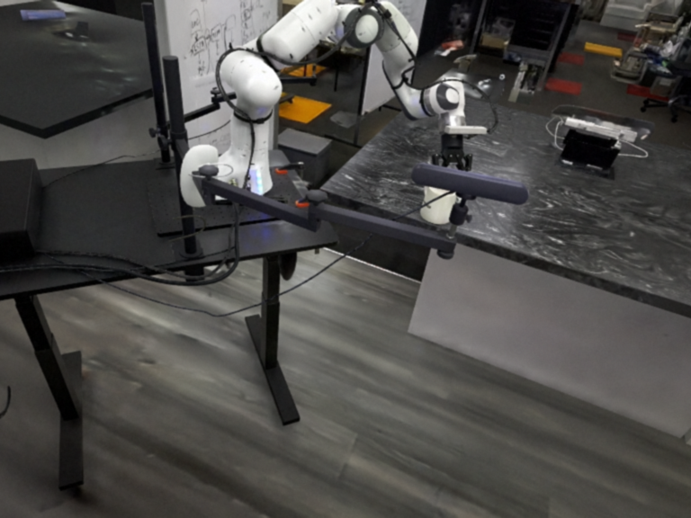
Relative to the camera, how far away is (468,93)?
8.447ft

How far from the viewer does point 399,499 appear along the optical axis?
1791mm

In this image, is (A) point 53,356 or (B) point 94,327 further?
(B) point 94,327

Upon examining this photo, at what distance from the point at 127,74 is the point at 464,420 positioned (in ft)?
7.338

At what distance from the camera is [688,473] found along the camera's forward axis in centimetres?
203.0

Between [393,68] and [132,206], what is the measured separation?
0.896m

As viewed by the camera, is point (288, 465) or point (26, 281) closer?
point (26, 281)

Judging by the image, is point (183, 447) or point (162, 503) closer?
point (162, 503)

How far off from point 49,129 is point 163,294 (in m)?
1.012

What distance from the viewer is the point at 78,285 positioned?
44.72 inches

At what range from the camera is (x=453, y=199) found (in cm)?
146.4

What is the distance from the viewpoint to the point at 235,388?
6.843 ft

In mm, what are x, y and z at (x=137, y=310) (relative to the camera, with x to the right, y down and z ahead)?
(-1053, 262, 2374)

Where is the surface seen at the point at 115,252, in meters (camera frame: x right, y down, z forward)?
(-0.605, -0.017, 1.234)

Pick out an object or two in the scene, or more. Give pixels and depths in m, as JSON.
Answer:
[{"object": "white power strip", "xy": [632, 135], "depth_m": 2.239}, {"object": "black outlet flap lid", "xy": [575, 147], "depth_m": 1.991}]

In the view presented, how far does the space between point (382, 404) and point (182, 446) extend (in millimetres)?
851

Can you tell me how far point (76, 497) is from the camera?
1.649m

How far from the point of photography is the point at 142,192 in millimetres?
1469
